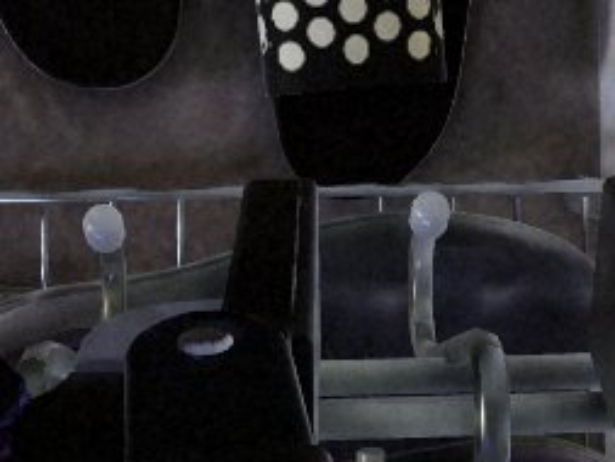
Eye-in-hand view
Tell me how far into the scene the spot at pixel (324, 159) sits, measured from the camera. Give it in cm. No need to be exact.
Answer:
~69 centimetres.
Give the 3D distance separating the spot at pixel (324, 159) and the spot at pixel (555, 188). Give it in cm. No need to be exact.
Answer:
~16 centimetres.
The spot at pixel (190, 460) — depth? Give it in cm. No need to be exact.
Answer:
~7 centimetres.
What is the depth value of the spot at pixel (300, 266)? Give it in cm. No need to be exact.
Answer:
~11 centimetres.
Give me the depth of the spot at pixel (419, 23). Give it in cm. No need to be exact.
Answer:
~66 centimetres.
